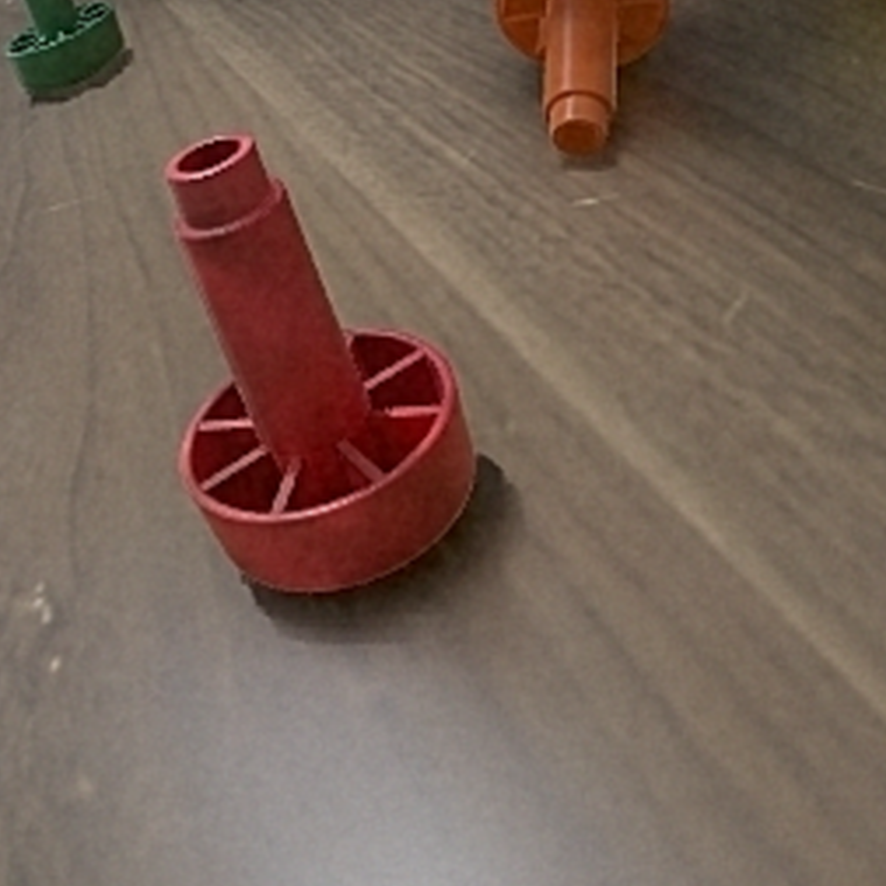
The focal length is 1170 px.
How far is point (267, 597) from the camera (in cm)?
13.4
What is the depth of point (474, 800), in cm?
10.8
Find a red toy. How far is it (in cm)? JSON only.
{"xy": [344, 457], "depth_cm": 12.7}
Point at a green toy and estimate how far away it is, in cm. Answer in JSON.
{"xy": [71, 29], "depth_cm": 29.5}
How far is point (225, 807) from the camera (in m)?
0.112
